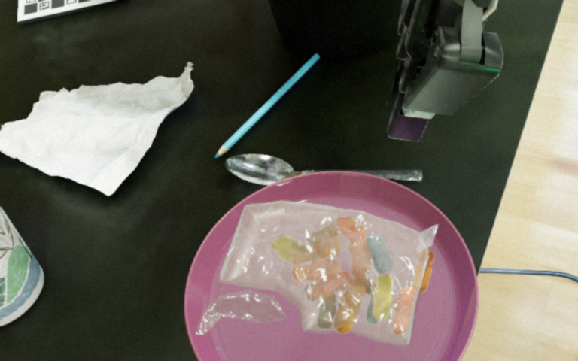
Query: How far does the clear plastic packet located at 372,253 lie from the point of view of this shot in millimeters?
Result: 318
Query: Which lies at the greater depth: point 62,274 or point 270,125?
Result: point 270,125
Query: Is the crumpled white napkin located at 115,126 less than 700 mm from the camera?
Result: yes
